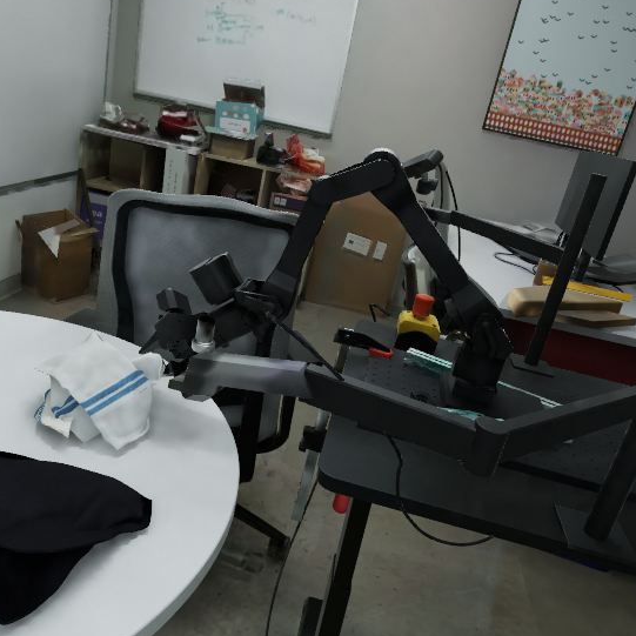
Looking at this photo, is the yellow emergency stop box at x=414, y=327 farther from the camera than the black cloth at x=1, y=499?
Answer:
yes
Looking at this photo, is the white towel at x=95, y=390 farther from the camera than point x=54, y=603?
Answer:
yes
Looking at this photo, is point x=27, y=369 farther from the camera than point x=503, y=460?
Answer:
yes
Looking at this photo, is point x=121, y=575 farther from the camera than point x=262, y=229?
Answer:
no
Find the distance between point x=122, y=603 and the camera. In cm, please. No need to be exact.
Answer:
roughly 63cm
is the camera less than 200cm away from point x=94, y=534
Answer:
yes
